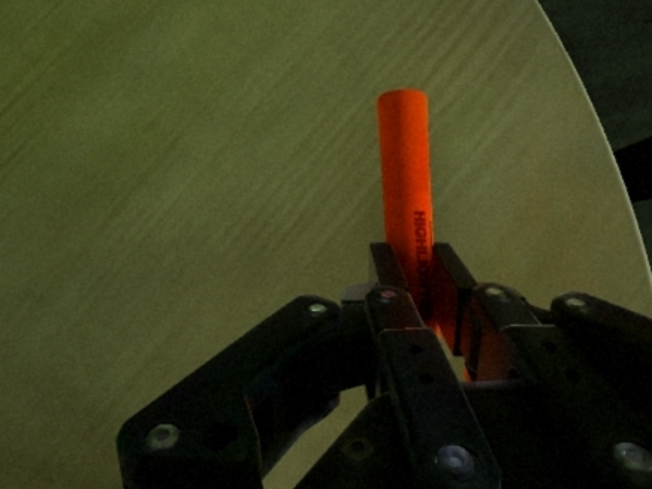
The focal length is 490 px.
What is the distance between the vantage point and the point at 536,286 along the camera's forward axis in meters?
0.220

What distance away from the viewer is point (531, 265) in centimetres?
22.0

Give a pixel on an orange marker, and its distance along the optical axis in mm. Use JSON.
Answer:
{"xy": [398, 123], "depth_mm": 165}

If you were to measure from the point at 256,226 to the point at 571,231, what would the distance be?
0.143 meters

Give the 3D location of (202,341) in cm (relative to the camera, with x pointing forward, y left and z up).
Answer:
(21.9, 5.4, -4.2)

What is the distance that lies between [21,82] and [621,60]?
1108 mm

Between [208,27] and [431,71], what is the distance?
0.354ft

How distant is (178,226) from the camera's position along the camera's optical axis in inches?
8.72

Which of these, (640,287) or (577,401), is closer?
(577,401)

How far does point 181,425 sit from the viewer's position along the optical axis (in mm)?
84

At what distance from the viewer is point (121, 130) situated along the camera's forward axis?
0.735ft

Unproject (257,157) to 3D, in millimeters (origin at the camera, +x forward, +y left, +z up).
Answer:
(223, 31, 40)

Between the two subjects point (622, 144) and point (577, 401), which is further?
point (622, 144)

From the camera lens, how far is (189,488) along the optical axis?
79 millimetres

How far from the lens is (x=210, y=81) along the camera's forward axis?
225 millimetres

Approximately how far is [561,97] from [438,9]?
2.82 inches

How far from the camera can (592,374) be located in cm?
8.9
